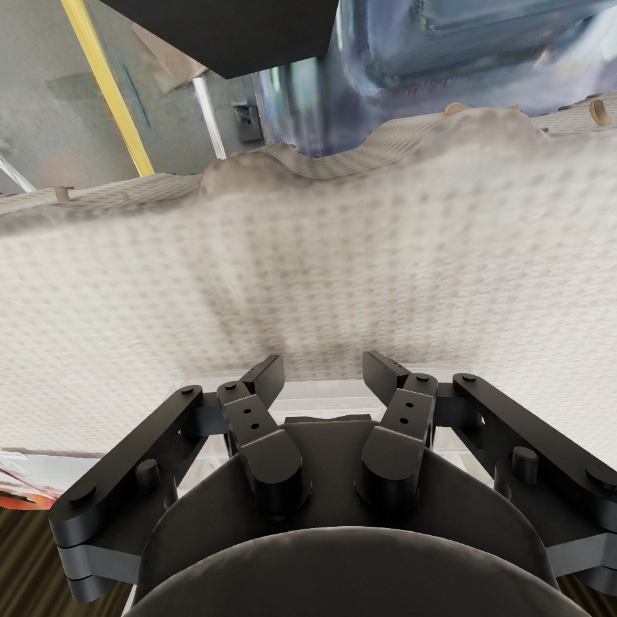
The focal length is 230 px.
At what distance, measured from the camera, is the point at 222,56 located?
23.7 cm

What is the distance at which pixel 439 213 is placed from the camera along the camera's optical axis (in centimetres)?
10.4

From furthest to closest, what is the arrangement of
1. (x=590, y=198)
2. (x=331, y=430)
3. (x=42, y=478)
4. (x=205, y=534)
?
(x=42, y=478)
(x=590, y=198)
(x=331, y=430)
(x=205, y=534)

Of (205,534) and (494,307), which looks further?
(494,307)

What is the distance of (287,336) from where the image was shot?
0.151 meters

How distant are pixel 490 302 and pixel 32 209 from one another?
241mm

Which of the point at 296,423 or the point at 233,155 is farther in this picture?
the point at 233,155

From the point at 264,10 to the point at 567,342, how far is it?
0.320 metres

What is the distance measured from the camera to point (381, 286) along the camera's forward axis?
12.8 centimetres

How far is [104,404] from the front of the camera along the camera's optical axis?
202 millimetres

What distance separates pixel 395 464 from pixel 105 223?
14.8cm

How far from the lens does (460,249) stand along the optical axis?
11.5cm

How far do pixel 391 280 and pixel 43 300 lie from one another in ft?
0.648

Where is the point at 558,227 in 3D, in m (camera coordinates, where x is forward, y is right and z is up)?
(0.108, 0.118, 0.038)

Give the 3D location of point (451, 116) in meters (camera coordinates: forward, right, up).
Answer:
(0.090, 0.057, 0.076)

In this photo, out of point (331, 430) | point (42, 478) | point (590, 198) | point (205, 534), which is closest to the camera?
point (205, 534)

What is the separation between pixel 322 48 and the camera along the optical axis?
0.917 ft

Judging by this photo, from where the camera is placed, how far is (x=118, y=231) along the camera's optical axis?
0.364 ft

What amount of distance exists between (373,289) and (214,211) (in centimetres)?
8.9

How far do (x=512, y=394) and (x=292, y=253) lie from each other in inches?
8.54

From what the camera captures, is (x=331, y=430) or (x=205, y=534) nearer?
(x=205, y=534)

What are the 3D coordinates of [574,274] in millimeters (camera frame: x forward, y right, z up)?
(123, 143, 18)

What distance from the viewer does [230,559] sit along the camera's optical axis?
2.5 cm
